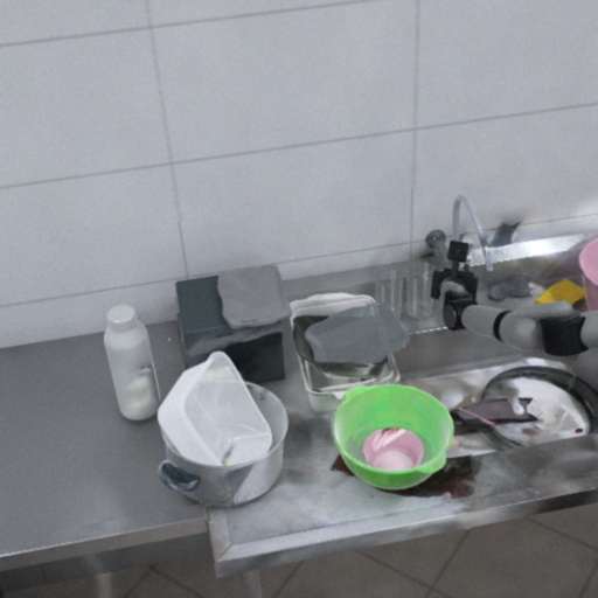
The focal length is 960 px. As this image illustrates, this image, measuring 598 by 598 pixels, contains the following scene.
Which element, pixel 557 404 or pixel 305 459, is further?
pixel 557 404

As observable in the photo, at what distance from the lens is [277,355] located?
2.19 metres

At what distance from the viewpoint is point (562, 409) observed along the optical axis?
7.544 ft

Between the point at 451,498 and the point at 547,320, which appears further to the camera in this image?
the point at 451,498

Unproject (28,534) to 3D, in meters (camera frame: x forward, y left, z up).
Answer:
(1.905, 0.539, -0.469)

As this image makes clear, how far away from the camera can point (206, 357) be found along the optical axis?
2157 mm

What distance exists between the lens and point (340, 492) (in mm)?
1968

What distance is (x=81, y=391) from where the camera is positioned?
7.313 ft

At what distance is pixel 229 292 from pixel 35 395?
51.7 centimetres

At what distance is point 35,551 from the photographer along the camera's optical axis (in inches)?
73.34

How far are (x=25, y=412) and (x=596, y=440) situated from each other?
1.27 metres

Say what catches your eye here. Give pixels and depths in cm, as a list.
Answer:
- bottle (143, 388): 208.6 cm
- green plastic colander (389, 412): 205.2 cm
- steel pot (221, 486): 189.6 cm
- metal tap (487, 264): 208.9 cm

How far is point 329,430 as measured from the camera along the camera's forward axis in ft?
6.92

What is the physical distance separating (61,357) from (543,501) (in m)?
1.18

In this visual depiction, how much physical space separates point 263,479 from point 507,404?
0.69 m

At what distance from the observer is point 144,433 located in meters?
2.11

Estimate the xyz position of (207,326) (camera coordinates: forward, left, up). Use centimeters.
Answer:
(211.6, 20.3, -6.1)

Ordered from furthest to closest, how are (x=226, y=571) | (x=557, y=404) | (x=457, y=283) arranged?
(x=557, y=404) > (x=457, y=283) > (x=226, y=571)
